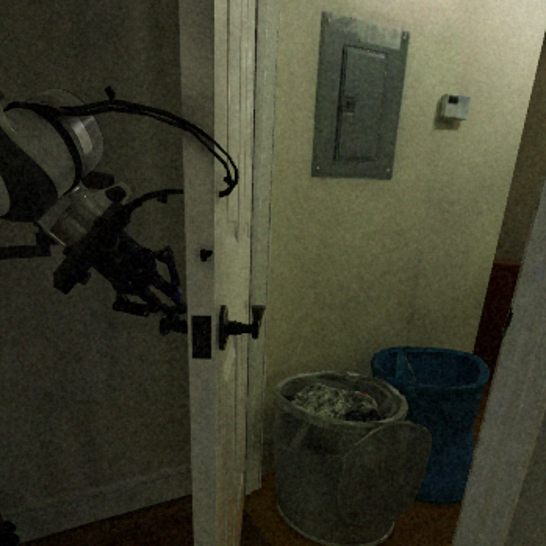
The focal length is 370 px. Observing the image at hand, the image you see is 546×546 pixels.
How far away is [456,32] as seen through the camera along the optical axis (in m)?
1.773

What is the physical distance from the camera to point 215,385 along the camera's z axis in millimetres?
467

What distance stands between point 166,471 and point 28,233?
3.175ft

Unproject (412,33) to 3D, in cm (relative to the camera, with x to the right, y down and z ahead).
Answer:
(45.3, -80.4, 165.6)

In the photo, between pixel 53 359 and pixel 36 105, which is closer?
pixel 36 105

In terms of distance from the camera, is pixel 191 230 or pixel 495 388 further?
pixel 495 388

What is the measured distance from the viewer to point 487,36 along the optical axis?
1.870 metres

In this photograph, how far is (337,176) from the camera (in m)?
1.546

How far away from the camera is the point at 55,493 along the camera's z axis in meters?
1.043

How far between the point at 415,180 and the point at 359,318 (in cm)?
59.6

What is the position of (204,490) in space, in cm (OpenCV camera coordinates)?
(-10.1, 32.1, 48.2)

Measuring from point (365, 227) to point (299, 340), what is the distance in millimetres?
520

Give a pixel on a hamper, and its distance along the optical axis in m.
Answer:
(335, 488), 1.167 m

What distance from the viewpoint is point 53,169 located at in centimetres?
39.6

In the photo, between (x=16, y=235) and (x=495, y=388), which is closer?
(x=495, y=388)

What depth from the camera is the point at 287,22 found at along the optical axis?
4.494 feet

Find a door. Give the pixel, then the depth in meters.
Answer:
(219, 321), 0.490 meters

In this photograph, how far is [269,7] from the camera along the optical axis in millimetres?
1238

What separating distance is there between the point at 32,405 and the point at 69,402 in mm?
113
